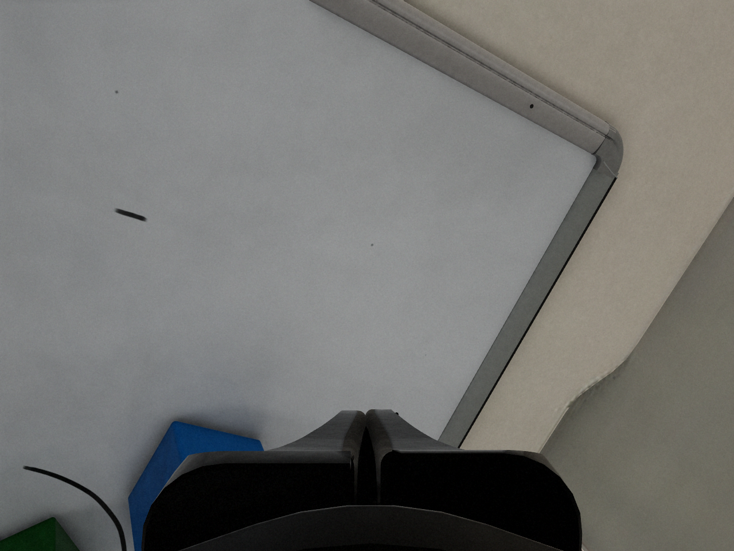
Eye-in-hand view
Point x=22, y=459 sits 27cm from the camera.
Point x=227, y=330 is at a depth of 28cm.
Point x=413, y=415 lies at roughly 36cm from the camera.
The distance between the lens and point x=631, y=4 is 31cm.
